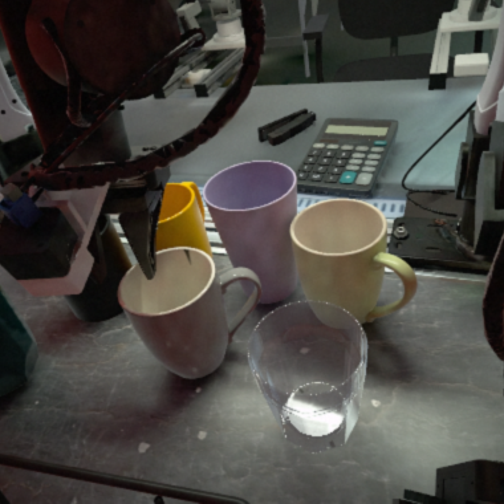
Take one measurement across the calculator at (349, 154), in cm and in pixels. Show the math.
Real size ≈ 11.5 cm
Endpoints: (309, 150), (387, 159)
Apparent size = √((387 − 309)² + (159 − 150)²) = 79 px
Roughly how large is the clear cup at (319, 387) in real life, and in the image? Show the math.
Real size ≈ 11.2 cm
Endpoints: (291, 302), (339, 446)
Apparent size = √((339 − 291)² + (446 − 302)²) = 152 px
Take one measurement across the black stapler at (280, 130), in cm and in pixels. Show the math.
Real size ≈ 11.4 cm
Endpoints: (258, 140), (315, 116)
Apparent size = √((315 − 258)² + (140 − 116)²) = 62 px
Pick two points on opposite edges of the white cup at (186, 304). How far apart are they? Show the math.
Real size ≈ 11.0 cm
Endpoints: (128, 269), (233, 334)
Apparent size = √((233 − 128)² + (334 − 269)²) = 123 px
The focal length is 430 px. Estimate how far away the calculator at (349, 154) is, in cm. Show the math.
Depth = focal length × real size / apparent size = 430 × 11.5 / 79 = 62.6 cm
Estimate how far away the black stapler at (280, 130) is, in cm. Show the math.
Depth = focal length × real size / apparent size = 430 × 11.4 / 62 = 79.1 cm
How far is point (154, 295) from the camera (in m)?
0.397
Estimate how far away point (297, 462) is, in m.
0.324
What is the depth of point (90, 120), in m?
0.251
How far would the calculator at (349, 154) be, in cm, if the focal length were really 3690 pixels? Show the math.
Depth = focal length × real size / apparent size = 3690 × 11.5 / 79 = 537.2 cm
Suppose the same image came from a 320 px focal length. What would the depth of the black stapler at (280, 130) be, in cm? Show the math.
Depth = focal length × real size / apparent size = 320 × 11.4 / 62 = 58.8 cm
